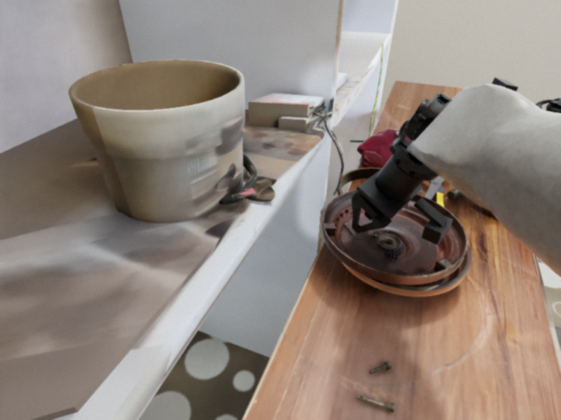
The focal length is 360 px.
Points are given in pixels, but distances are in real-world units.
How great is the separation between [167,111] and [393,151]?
328 mm

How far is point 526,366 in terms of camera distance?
19.15 inches

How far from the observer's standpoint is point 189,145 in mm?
305

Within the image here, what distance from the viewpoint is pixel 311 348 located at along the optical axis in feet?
1.66

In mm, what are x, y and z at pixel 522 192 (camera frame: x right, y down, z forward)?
(157, -12, 234)

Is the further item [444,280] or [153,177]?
[444,280]

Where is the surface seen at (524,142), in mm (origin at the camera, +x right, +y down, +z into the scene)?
(169, -47, 250)

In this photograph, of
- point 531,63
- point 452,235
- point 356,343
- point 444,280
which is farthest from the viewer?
point 531,63

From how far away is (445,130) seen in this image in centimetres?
35.5

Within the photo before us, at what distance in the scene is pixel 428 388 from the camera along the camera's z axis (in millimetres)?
462

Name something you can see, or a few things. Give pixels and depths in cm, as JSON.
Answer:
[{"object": "beige pot", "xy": [172, 161], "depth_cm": 31.2}, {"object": "small carton", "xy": [282, 109], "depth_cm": 53.0}]

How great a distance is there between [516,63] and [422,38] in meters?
0.51

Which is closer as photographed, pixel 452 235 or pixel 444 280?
pixel 444 280

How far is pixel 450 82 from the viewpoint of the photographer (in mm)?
2105

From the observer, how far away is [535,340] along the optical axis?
518mm

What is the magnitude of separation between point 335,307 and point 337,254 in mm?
83

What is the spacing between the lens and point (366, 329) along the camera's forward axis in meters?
0.53

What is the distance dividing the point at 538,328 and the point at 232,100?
1.800ft
